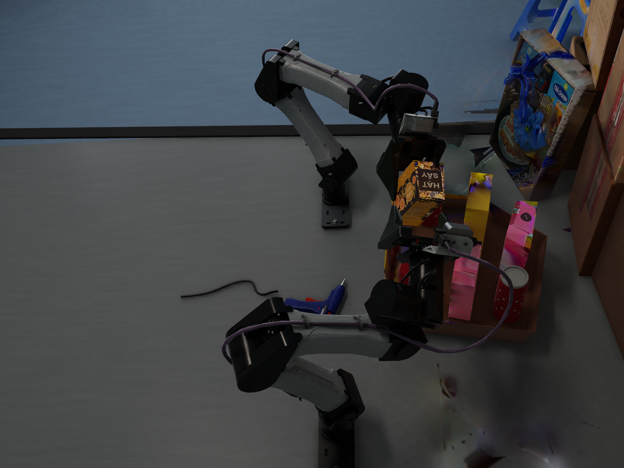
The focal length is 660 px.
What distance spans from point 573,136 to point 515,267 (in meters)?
0.400

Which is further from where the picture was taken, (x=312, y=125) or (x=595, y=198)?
(x=312, y=125)

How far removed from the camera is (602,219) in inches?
52.39

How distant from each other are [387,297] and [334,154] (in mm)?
629

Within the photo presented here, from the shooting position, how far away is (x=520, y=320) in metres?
1.372

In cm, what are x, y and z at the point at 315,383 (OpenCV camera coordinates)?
(0.5, 25.1, 110.1)

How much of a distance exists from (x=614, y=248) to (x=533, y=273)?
0.587 feet

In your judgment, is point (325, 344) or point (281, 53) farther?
point (281, 53)

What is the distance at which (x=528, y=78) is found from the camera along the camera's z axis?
1554 millimetres

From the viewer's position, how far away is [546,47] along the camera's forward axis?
151.0 cm

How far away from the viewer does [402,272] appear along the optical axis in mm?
1319

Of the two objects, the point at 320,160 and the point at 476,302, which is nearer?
the point at 476,302

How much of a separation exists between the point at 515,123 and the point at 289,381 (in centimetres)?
95.9

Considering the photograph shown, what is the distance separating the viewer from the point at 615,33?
1293 millimetres

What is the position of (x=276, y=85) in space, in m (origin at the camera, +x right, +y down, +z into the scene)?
(-0.078, -0.328, 1.449)

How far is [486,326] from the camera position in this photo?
133.4 cm

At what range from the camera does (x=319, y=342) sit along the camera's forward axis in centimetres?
100.3
